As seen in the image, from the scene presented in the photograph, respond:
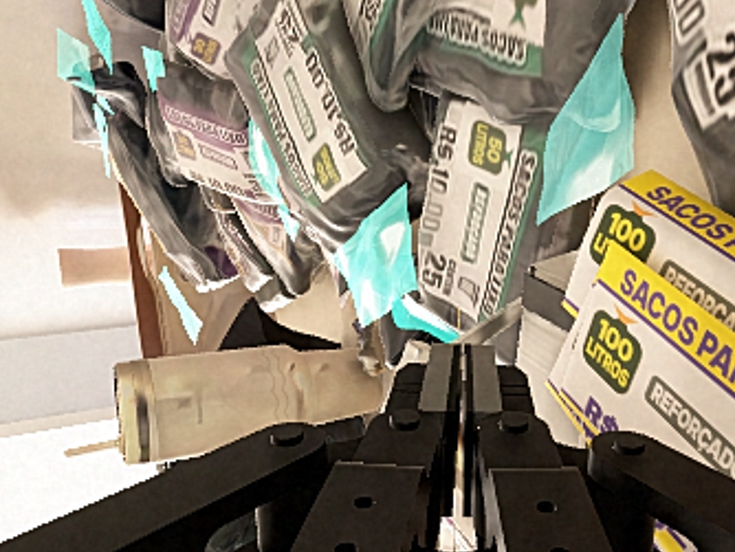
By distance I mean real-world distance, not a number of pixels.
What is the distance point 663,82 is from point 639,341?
15.4cm

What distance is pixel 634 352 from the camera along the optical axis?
29.0 centimetres

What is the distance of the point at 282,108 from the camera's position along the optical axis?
576 millimetres

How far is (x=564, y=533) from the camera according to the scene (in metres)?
0.07

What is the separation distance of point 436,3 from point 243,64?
20.5cm

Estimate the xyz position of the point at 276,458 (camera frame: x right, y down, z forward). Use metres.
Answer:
(-0.013, 0.028, 0.105)

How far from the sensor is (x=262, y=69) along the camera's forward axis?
58.4 centimetres

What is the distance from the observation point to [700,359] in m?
0.26

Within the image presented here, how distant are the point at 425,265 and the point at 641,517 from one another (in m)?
0.41

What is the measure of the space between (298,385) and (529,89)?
0.41 meters

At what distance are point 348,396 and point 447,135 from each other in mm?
355

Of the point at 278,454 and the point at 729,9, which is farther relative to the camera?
the point at 729,9

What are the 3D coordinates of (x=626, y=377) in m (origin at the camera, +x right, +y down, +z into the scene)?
(0.119, 0.046, 0.297)

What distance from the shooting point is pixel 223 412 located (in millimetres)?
674

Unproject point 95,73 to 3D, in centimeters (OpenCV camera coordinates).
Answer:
(-29.8, -22.6, 84.1)

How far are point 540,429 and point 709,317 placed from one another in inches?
6.96

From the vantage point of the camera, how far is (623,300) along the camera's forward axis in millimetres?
295

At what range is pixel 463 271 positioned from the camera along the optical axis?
0.48 metres

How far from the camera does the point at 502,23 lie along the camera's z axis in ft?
1.30
